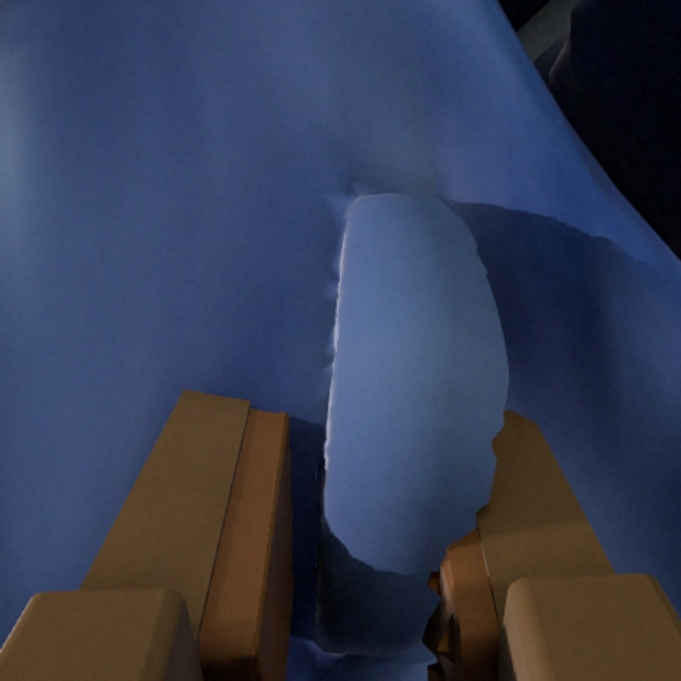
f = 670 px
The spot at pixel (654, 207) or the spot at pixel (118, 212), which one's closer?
the spot at pixel (118, 212)

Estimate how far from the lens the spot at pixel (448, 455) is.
3.6 centimetres

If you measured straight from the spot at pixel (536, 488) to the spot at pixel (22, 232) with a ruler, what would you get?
4.5 centimetres

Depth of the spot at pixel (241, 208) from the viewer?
5.5 centimetres

